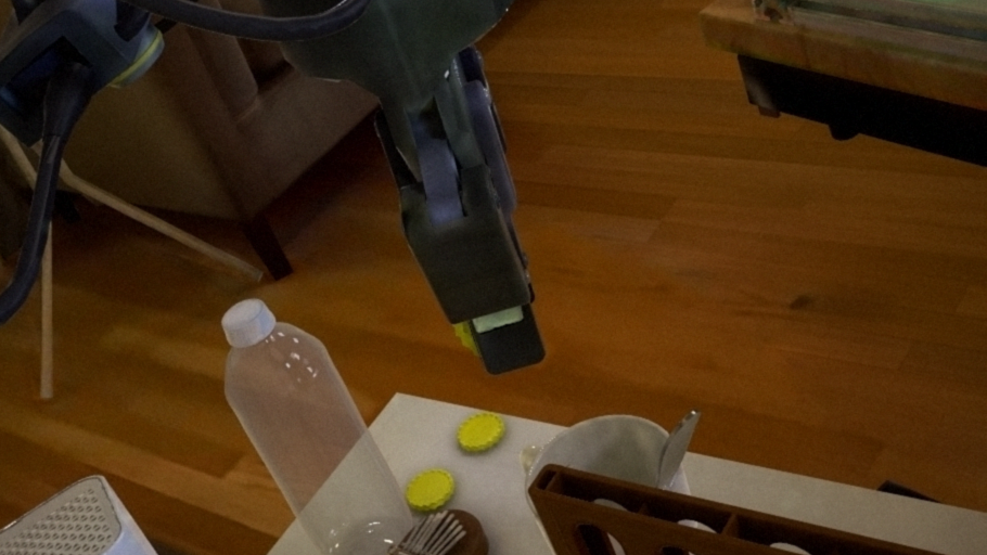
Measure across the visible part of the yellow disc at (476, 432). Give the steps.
Real size ≈ 3.2 cm
Edge pixels: (458, 440), (503, 422)
Apparent size = √((503 - 458)² + (440 - 422)²) = 48 px
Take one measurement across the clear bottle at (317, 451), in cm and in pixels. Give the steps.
Real size ≈ 6.3 cm
Edge pixels: (272, 476), (366, 425)
Apparent size = √((366 - 272)² + (476 - 425)²) = 107 px
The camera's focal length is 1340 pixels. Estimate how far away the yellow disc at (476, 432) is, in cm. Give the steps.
Depth = focal length × real size / apparent size = 1340 × 3.2 / 48 = 89.3 cm
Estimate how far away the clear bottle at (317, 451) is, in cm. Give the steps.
Depth = focal length × real size / apparent size = 1340 × 6.3 / 107 = 78.9 cm
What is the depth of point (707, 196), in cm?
210.2
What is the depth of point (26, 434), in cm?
227.0
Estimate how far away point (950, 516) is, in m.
0.71
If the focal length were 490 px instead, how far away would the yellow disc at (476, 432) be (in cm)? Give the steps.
Depth = focal length × real size / apparent size = 490 × 3.2 / 48 = 32.7 cm
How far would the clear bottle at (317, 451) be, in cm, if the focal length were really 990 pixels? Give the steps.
Depth = focal length × real size / apparent size = 990 × 6.3 / 107 = 58.3 cm
